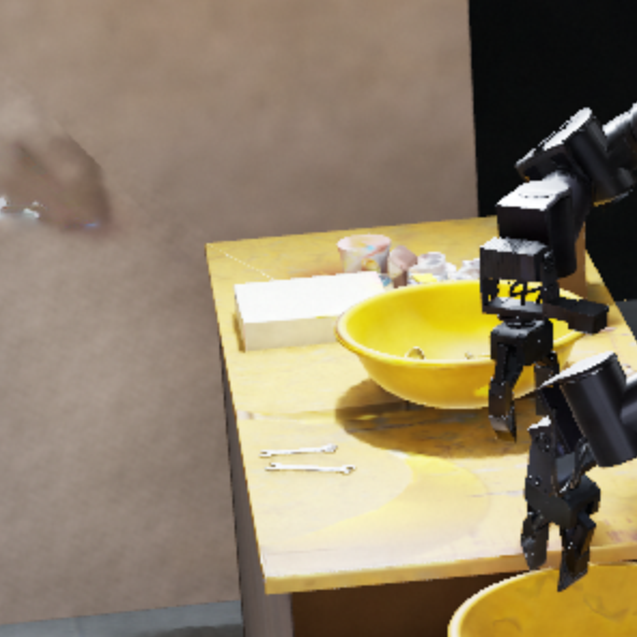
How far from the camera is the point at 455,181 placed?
18.621 ft

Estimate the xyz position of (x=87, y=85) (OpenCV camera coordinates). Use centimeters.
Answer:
(-44.3, -44.6, 553.4)

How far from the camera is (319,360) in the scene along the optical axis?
4539 mm

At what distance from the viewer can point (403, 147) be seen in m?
5.640

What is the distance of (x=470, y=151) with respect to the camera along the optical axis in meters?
5.660

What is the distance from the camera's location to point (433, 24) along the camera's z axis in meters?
5.570

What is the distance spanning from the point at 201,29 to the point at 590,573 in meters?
2.080

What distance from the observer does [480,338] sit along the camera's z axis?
447.0 centimetres

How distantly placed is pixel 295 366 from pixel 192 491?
1.352 m

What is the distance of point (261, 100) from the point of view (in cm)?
557.9

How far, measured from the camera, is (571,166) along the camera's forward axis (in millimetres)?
4057

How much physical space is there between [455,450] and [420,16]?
1618mm

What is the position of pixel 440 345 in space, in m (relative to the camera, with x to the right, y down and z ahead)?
(0.189, 0.042, 4.466)

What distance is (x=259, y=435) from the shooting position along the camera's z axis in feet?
13.935

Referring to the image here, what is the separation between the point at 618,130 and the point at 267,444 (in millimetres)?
684

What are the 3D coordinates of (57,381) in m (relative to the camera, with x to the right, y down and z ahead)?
(-0.519, 0.126, 5.719)
